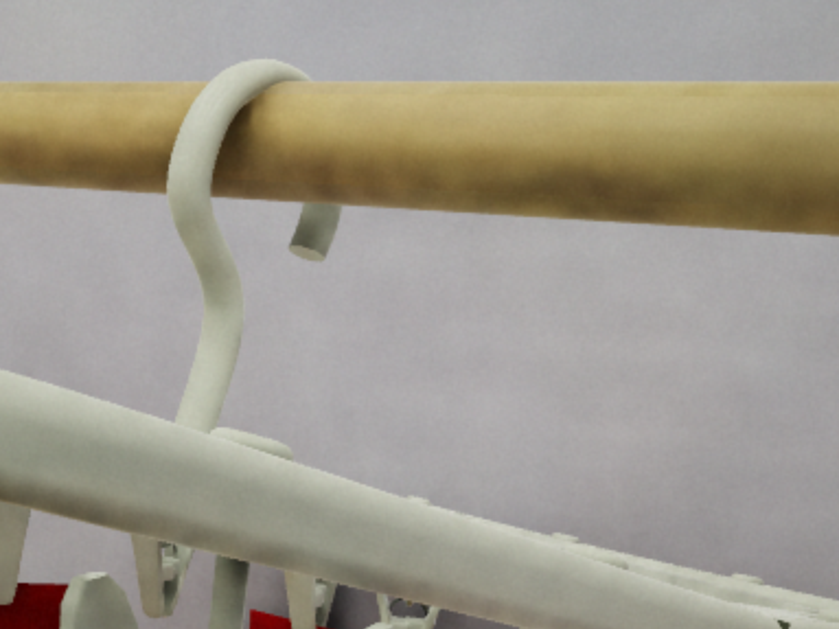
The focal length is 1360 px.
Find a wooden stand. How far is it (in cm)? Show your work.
Location: (607, 165)
Edges: (613, 81), (613, 220)
Size in the image = 220 - 81 = 139 px
True size: about 2.9 cm
Distance = focal length * true size / size in the image = 1360 * 2.9 / 139 = 28.4 cm
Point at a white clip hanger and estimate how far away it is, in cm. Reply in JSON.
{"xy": [592, 595], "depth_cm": 19.2}
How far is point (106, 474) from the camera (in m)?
0.130
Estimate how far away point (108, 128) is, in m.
0.365
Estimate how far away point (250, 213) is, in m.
0.608
